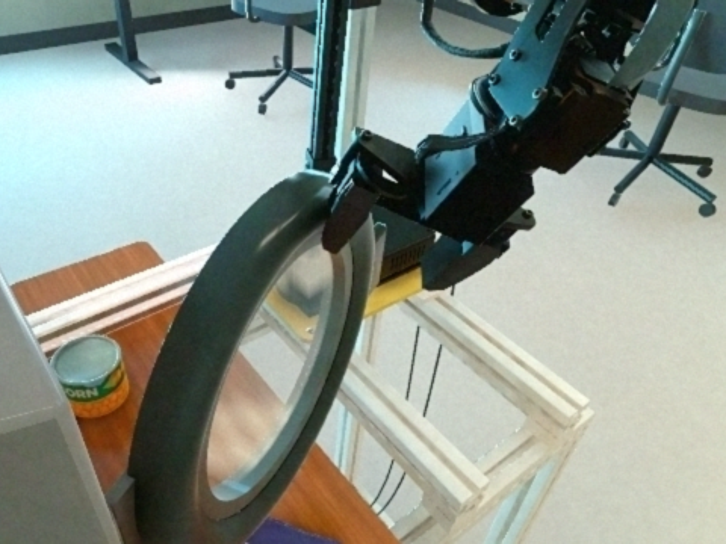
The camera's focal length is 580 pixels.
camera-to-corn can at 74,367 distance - 55.0cm.
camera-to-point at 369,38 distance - 68.8cm.
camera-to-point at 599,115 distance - 20.7cm.
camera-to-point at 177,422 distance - 24.1cm.
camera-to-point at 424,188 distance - 25.9cm.
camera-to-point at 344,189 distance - 26.8cm.
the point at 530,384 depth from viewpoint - 61.1cm.
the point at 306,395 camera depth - 43.6cm.
